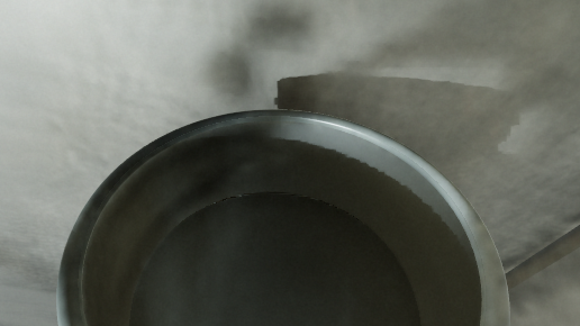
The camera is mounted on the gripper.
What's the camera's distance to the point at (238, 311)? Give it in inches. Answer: 5.3
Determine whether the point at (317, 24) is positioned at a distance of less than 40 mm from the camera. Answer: No
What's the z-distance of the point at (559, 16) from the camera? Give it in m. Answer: 0.077
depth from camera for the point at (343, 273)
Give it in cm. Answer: 10.0
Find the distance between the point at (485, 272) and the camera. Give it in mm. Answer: 39
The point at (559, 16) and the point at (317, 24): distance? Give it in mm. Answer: 55
